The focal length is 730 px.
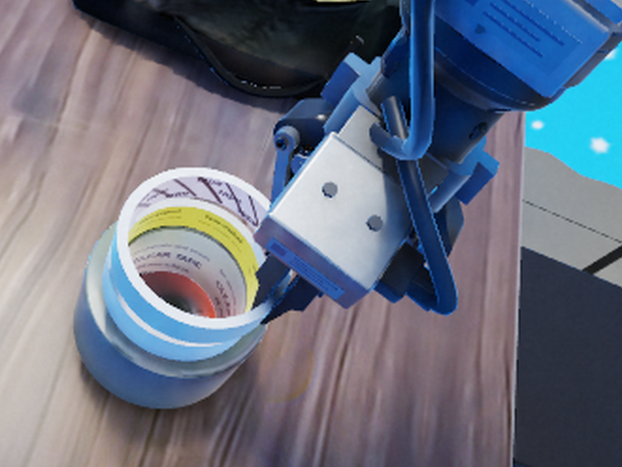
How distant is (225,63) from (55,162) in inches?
6.62

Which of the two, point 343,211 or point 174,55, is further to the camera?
point 174,55

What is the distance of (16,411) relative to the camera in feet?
1.392

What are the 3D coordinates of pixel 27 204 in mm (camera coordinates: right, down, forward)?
(-195, -20, 491)

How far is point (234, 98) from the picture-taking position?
1.993ft

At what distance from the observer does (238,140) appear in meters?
0.588

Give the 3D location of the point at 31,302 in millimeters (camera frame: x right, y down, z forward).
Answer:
(-181, 44, 460)

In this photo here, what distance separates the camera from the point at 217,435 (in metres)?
0.466

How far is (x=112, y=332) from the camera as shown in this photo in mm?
404

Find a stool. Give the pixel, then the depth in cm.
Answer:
[589, 383], 98.8 cm

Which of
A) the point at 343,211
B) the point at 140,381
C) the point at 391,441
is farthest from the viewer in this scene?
the point at 391,441

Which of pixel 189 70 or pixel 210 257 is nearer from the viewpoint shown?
pixel 210 257

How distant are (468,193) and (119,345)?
8.36 inches

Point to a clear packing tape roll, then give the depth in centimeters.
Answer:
(153,381), 41.3 centimeters

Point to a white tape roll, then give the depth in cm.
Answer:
[142, 294], 35.4 cm

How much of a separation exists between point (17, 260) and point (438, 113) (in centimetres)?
31.7

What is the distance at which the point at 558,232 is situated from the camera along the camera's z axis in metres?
1.784

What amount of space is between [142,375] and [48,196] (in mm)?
165

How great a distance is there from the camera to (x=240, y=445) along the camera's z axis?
468 mm

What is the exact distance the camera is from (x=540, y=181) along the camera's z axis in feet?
6.053
